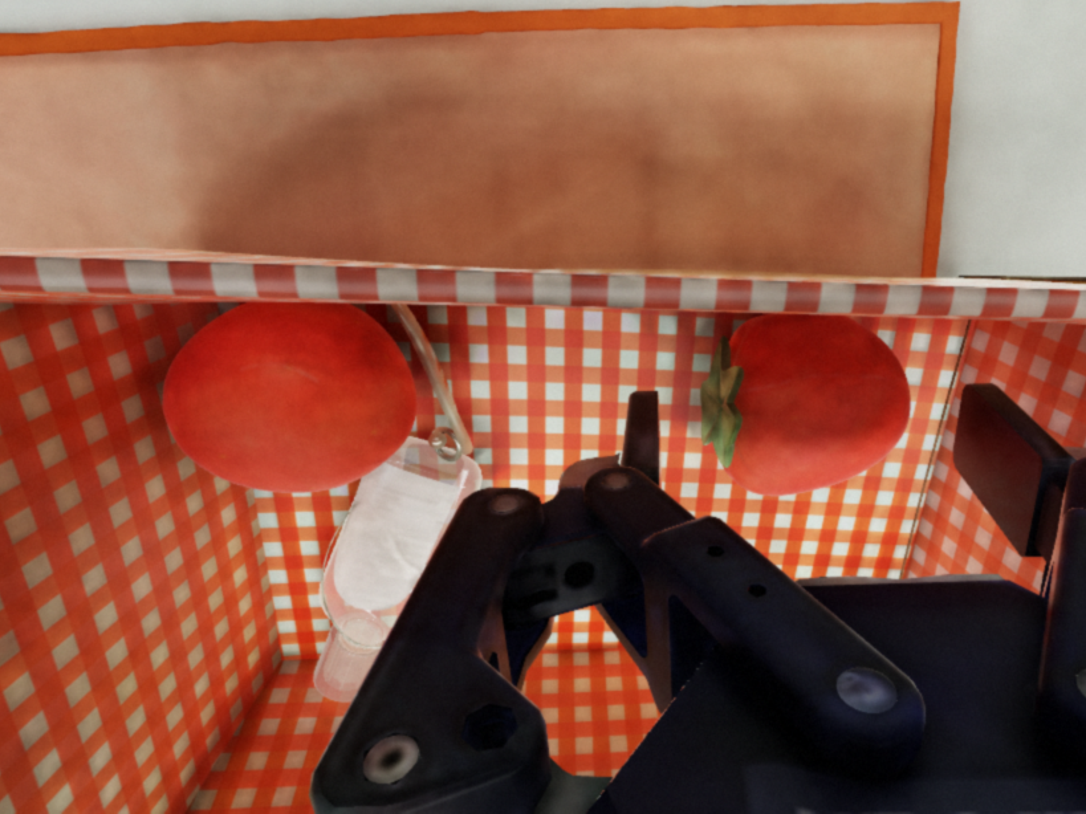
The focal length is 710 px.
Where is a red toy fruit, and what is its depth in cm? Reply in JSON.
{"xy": [798, 407], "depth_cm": 15.7}
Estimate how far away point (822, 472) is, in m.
0.168
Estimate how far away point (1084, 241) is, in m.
0.215
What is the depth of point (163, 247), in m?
0.187
